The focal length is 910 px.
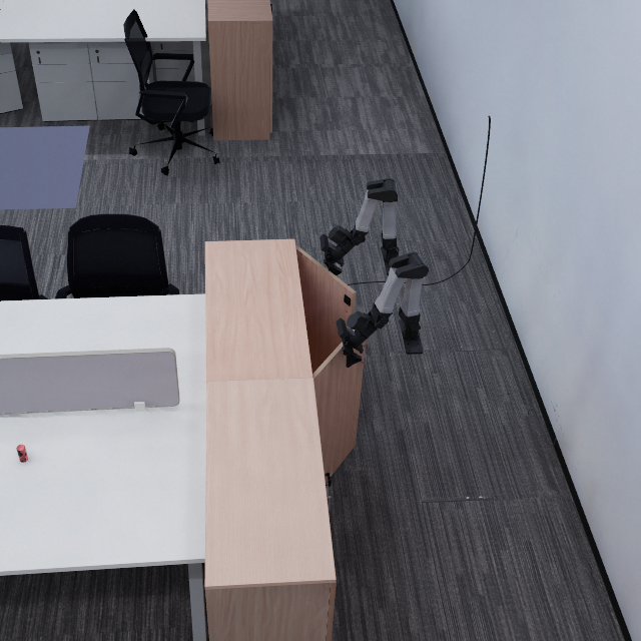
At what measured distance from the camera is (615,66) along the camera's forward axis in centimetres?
364.1

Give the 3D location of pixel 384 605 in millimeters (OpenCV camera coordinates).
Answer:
(265, 1186, 3796)

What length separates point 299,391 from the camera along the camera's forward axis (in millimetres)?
3473

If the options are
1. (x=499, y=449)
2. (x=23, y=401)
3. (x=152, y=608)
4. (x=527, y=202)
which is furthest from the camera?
(x=527, y=202)

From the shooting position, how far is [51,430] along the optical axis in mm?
3475

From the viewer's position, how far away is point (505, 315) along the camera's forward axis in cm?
520.0

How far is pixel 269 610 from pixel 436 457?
5.376 feet

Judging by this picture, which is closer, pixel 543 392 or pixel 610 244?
pixel 610 244

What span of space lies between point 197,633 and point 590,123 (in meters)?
2.650

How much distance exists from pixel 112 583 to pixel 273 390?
114.3cm

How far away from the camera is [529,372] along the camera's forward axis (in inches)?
189.85

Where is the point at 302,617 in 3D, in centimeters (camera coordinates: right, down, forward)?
(-5.8, 97.8, 300.6)

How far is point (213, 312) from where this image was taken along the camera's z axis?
3.791 metres

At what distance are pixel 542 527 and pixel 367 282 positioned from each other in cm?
185.1

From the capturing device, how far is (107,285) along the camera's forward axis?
4.340 meters

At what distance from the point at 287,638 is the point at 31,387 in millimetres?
1321

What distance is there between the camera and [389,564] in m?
3.945

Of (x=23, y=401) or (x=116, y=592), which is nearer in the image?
(x=23, y=401)

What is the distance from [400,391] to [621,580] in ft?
4.785

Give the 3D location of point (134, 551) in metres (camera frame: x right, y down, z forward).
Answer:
(-0.629, 0.782, 3.090)

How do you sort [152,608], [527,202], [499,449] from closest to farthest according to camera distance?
1. [152,608]
2. [499,449]
3. [527,202]

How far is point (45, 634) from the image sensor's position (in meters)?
3.642

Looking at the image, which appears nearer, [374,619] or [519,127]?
[374,619]
